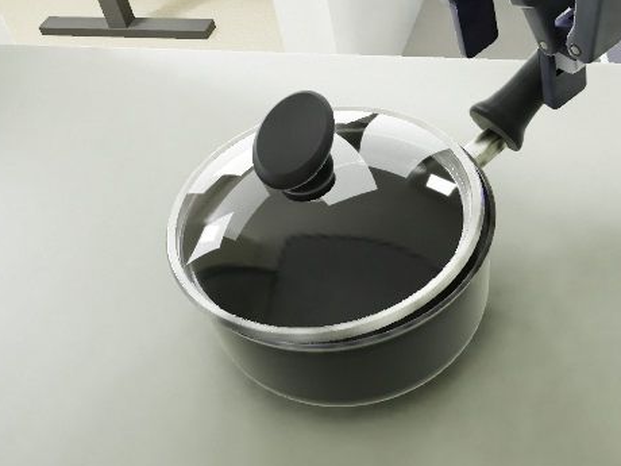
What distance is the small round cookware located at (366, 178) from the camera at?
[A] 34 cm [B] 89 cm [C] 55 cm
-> A
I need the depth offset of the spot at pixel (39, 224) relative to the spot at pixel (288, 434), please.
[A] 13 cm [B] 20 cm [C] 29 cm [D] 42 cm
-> A
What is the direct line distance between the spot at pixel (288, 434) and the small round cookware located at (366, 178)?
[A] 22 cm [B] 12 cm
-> B
